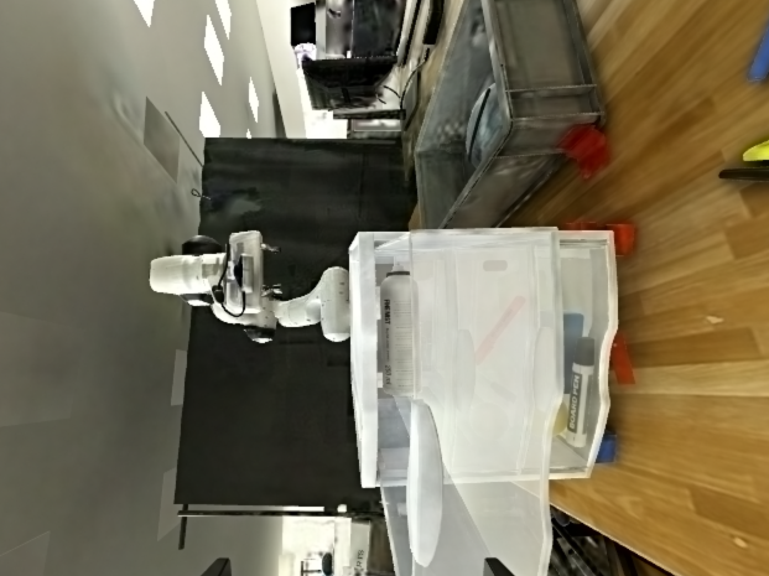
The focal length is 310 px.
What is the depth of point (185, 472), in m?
1.214
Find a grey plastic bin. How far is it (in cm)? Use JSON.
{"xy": [534, 34], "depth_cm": 41.2}
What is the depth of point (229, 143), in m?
1.675
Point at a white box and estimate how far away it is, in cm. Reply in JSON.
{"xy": [504, 379], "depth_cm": 15.1}
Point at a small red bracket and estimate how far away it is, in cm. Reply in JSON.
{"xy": [587, 152], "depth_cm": 40.2}
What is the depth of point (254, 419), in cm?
126.8
